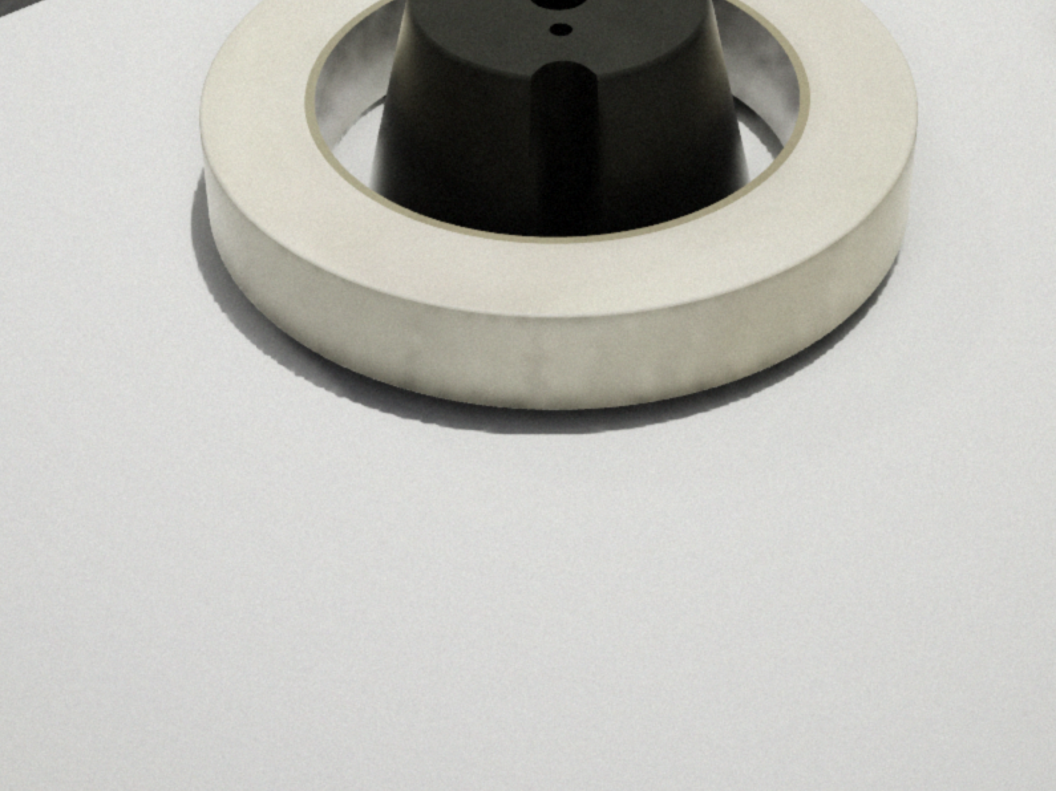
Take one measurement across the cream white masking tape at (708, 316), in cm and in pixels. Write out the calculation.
Actual span ≈ 10.8 cm
Opposite edges: (203, 159), (913, 159)
Span in the image = 913 - 203 = 710 px
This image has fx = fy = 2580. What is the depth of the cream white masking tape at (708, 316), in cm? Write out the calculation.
Depth = focal length × actual span / span in the image = 2580 × 10.8 / 710 = 39.2 cm
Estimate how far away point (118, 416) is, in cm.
37.7
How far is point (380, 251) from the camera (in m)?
0.38
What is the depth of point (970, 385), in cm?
37.7
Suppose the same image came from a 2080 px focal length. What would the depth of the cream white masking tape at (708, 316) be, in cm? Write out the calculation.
Depth = focal length × actual span / span in the image = 2080 × 10.8 / 710 = 31.6 cm
